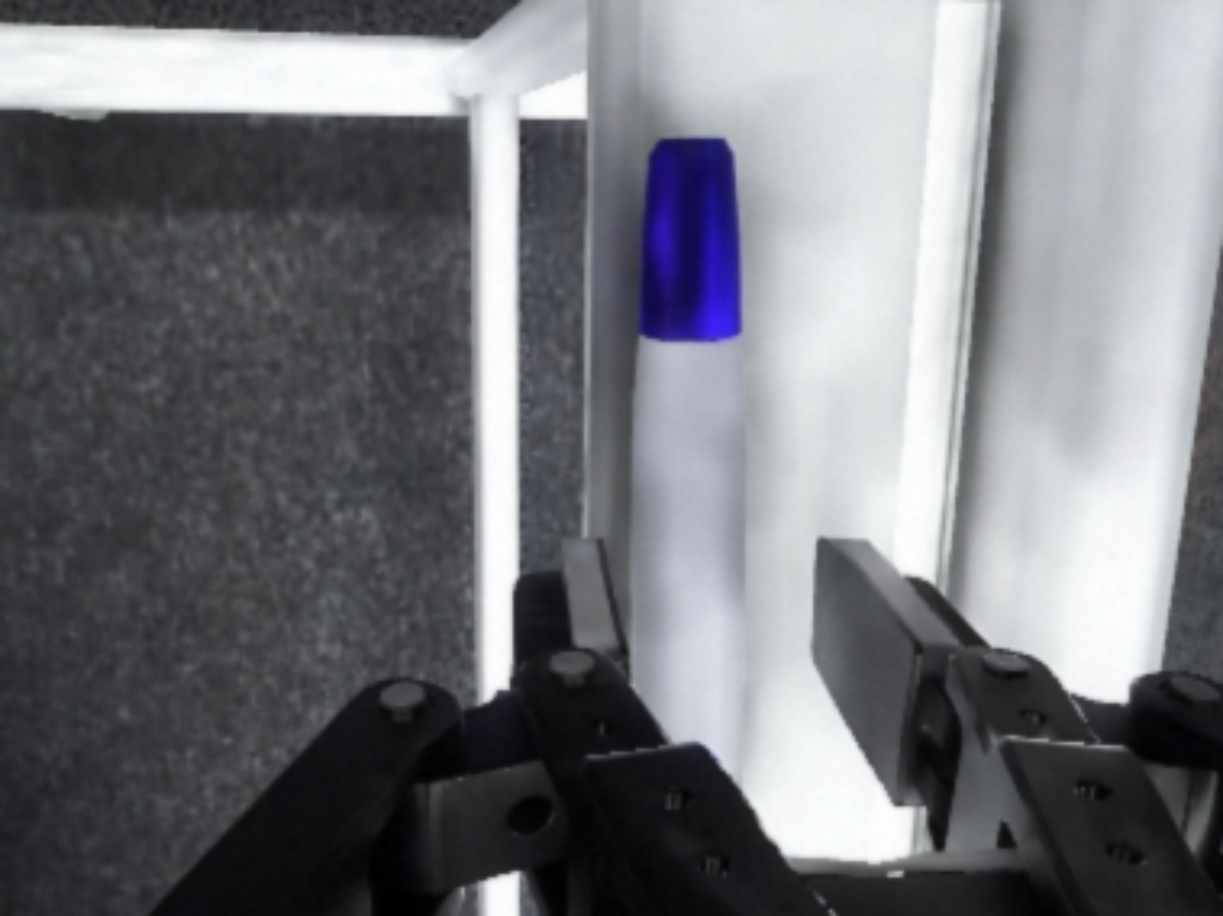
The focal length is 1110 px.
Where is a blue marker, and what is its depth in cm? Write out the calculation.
Pixel: (692, 569)
Edges: (632, 562), (745, 562)
Apparent span = 745 − 632 = 113 px
Actual span ≈ 1.7 cm
Depth = focal length × actual span ÷ apparent span = 1110 × 1.7 ÷ 113 = 16.7 cm
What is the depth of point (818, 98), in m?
0.171
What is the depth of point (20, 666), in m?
0.938
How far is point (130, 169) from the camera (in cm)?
87.0
